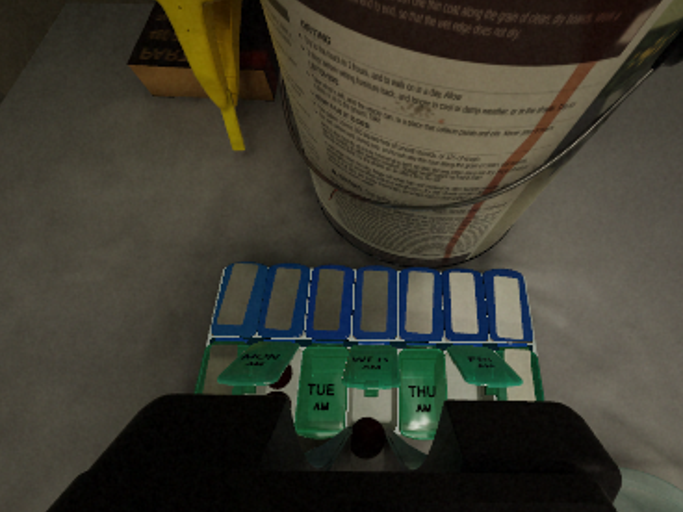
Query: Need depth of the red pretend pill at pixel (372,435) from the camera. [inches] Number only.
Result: 5
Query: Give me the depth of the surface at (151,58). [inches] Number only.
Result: 11
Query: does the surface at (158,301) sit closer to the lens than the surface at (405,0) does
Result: No.
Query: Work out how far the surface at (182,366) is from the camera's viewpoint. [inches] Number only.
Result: 8
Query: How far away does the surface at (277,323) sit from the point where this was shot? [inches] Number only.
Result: 7
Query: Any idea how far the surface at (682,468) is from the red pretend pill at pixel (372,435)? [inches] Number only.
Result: 8
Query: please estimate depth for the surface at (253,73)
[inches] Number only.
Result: 10
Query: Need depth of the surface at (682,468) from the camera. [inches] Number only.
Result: 6
